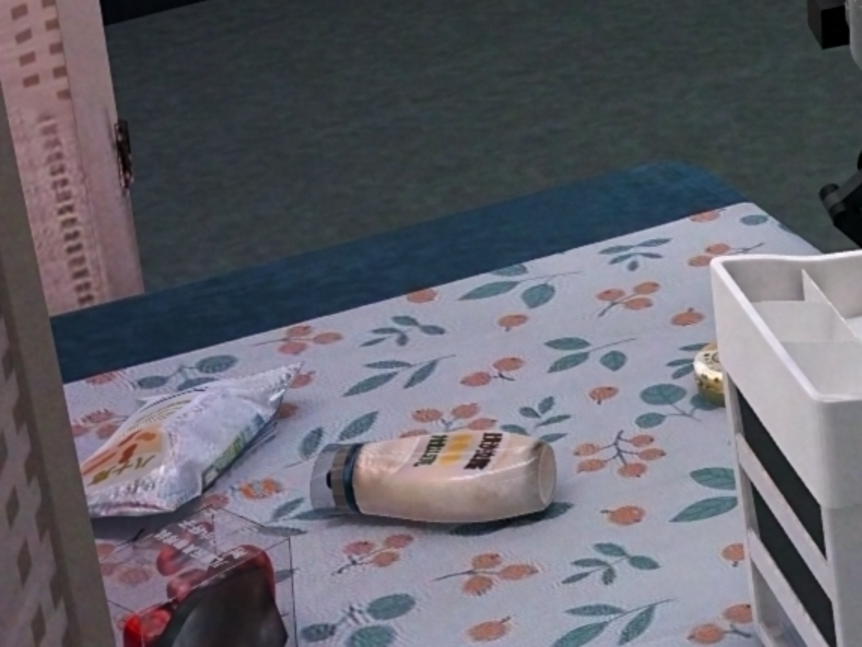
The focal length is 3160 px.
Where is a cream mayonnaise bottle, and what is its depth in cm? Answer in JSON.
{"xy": [406, 465], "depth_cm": 208.1}
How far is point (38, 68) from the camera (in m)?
2.468
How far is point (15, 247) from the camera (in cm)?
93.2
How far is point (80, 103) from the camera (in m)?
2.489
